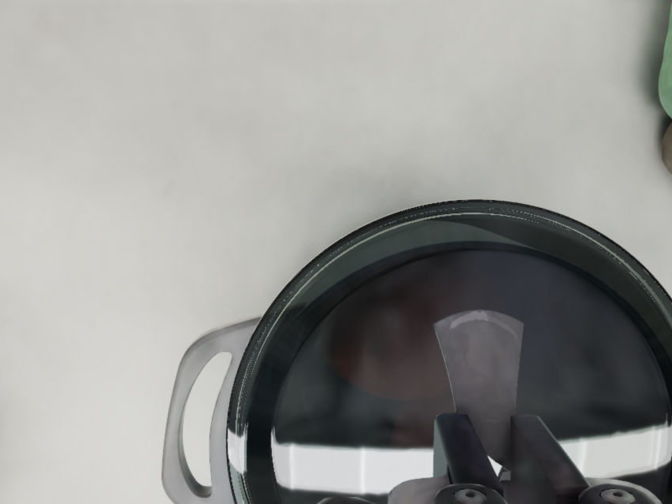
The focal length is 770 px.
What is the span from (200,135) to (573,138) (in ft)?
0.409

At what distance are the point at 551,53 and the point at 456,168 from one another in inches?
1.91

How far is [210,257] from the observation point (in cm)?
26.2

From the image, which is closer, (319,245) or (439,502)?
(439,502)

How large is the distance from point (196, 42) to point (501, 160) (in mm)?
108

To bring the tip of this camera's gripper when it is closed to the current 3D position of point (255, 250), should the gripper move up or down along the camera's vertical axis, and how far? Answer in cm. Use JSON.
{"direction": "up", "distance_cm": 4.5}

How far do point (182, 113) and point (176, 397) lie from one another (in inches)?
4.25

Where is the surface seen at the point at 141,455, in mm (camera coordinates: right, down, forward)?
(-69, 72, 272)

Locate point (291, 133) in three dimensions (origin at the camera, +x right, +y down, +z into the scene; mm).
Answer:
(-15, -39, 256)

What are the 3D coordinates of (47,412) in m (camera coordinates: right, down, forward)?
(-0.101, 0.056, 0.269)

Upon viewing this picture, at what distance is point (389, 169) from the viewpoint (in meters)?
0.259

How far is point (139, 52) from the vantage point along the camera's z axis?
0.251 metres

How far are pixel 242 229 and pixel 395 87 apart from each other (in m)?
0.070

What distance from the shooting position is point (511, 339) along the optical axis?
0.166 metres

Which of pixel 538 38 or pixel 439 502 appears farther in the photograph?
pixel 538 38

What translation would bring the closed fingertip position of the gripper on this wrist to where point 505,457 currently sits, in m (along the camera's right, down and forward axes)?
(0.004, -0.001, -0.005)

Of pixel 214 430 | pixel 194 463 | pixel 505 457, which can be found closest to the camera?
pixel 505 457

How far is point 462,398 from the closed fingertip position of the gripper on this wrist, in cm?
1.5

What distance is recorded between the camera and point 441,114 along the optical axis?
0.840 feet

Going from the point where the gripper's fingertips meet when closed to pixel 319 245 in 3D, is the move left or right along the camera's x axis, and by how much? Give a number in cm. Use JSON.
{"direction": "left", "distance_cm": 3.7}

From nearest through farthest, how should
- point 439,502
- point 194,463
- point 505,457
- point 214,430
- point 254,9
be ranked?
1. point 439,502
2. point 505,457
3. point 214,430
4. point 254,9
5. point 194,463

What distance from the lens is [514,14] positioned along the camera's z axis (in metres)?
0.252

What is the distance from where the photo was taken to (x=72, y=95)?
25.2cm

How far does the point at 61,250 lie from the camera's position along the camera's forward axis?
0.260 meters

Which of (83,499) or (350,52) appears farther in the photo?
(83,499)

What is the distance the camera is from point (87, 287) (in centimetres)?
26.2

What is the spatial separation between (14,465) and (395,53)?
0.194m
